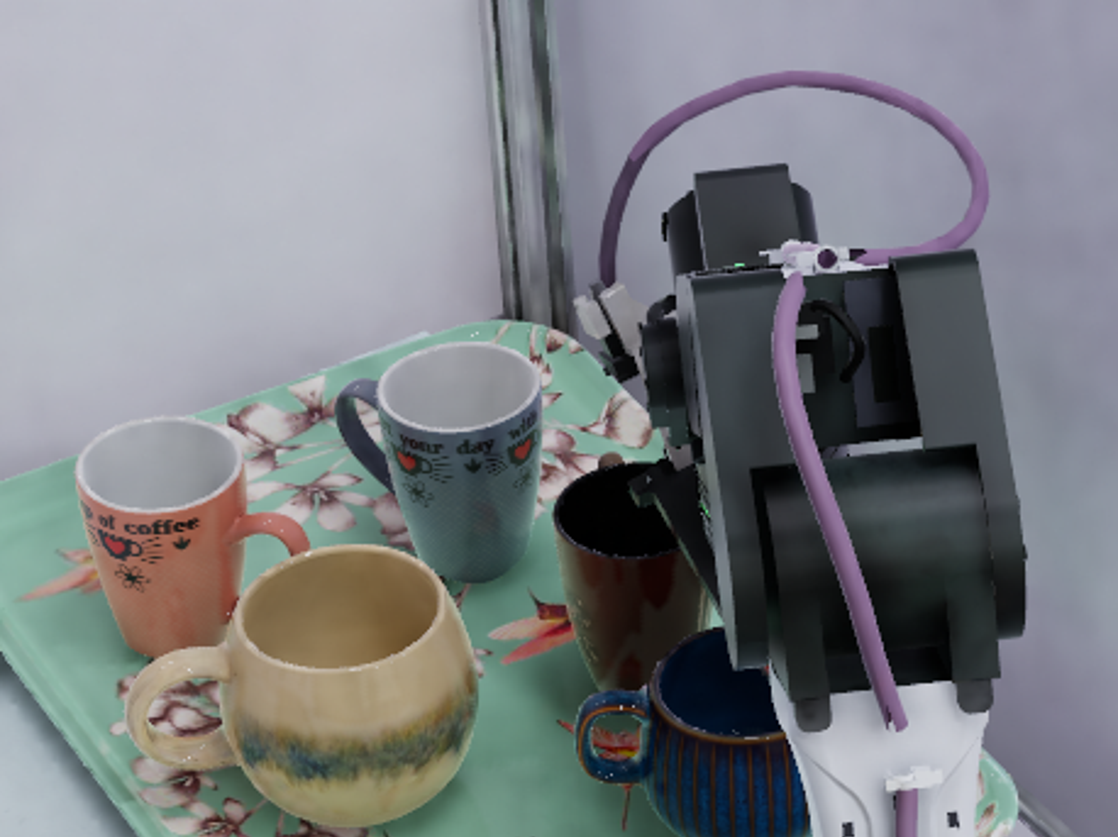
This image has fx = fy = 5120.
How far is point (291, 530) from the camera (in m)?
2.117
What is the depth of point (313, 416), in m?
2.303
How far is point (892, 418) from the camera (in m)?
1.619
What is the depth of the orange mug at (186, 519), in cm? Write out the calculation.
Physical size ~ 7.7 cm
Endpoints: (101, 583), (246, 474)
Apparent size = sqrt((246 - 101)**2 + (583 - 474)**2) = 181 px
Distance = focal length * physical size / apparent size = 5120 * 7.7 / 181 = 217.8 cm
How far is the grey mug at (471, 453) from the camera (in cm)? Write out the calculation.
Physical size ~ 9.7 cm
Endpoints: (408, 354), (529, 544)
Apparent size = sqrt((529 - 408)**2 + (544 - 354)**2) = 225 px
Distance = focal length * physical size / apparent size = 5120 * 9.7 / 225 = 220.7 cm
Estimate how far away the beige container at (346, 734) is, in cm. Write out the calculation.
Physical size ~ 10.9 cm
Endpoints: (238, 600), (409, 812)
Apparent size = sqrt((409 - 238)**2 + (812 - 600)**2) = 272 px
Distance = focal length * physical size / apparent size = 5120 * 10.9 / 272 = 205.2 cm
